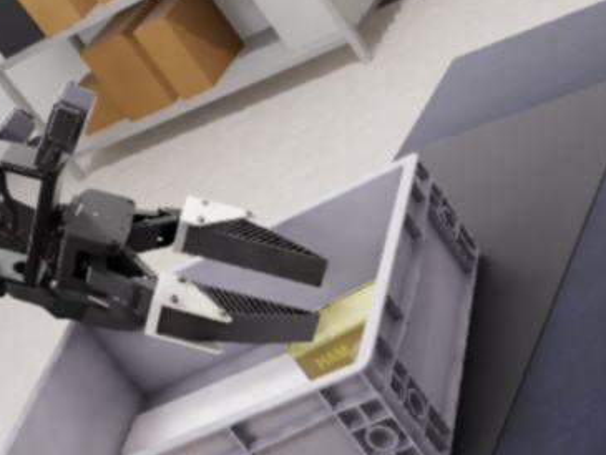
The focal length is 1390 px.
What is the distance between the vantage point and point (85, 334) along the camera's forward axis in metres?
1.329

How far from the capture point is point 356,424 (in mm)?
968

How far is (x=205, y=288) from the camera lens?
1.086 metres

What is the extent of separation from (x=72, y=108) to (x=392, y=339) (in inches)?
11.73

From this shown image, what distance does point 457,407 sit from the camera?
104.2 cm

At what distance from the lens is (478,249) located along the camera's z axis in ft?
4.011

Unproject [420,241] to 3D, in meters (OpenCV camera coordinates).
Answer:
(0.094, 0.011, 1.104)

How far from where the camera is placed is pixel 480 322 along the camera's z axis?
112.0cm

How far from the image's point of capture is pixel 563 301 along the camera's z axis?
3.530ft

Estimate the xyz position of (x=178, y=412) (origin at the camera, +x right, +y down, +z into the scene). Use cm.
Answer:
(-11.6, 17.2, 129.2)

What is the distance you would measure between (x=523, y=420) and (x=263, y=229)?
309 mm

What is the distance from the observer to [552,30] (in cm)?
153.9

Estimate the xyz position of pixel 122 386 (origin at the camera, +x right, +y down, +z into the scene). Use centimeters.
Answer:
(-17.5, 15.3, 134.5)

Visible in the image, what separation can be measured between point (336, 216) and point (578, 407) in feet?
1.095

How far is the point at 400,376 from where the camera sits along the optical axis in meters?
0.985
